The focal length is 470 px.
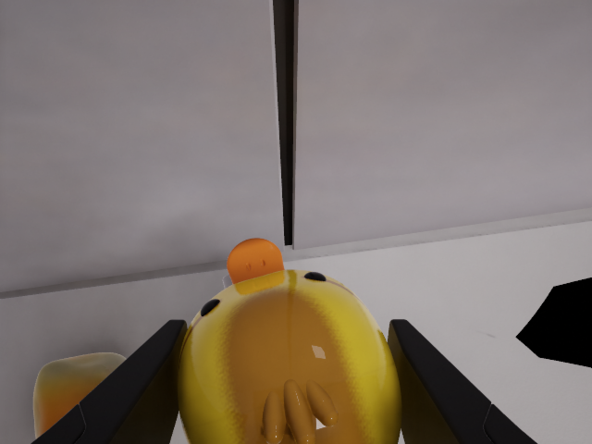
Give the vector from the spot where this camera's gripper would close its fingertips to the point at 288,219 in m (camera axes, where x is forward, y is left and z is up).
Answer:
(0.098, 0.000, 0.031)

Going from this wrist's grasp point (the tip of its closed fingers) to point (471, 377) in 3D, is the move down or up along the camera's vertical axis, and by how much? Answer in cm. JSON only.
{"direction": "down", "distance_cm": 4.8}

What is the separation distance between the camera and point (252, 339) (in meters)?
0.090

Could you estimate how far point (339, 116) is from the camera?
0.136m

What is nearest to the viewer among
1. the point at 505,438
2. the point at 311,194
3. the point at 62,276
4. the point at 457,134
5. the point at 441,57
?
the point at 505,438

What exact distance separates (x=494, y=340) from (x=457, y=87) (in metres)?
0.158

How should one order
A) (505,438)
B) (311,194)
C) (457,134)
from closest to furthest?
(505,438) → (457,134) → (311,194)

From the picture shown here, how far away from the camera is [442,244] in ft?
0.846

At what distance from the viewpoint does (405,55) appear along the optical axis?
114 millimetres

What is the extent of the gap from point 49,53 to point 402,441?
0.216m

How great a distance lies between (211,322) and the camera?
99 mm

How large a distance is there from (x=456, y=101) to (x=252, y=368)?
0.318 ft

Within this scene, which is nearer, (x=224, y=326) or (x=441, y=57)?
(x=224, y=326)

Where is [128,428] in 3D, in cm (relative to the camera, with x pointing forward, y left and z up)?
(8.7, 3.1, -3.8)

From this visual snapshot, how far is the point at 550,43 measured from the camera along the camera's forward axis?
118 mm

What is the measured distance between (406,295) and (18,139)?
191mm

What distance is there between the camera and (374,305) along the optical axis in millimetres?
247

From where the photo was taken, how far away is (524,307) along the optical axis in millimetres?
247

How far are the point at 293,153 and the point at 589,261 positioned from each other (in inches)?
7.59

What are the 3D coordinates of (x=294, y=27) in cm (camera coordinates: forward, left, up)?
(10.1, 0.0, 4.1)

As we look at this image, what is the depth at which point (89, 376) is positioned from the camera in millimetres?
189

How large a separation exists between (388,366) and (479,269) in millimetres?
176

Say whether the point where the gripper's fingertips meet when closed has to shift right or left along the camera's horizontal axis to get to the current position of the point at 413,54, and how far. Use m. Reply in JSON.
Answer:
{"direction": "right", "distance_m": 0.032}

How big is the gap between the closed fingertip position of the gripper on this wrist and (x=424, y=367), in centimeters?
3.9

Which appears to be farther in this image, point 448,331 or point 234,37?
point 448,331

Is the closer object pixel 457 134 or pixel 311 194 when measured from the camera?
pixel 457 134

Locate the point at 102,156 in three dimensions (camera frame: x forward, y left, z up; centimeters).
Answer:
(13.8, 5.6, 1.9)
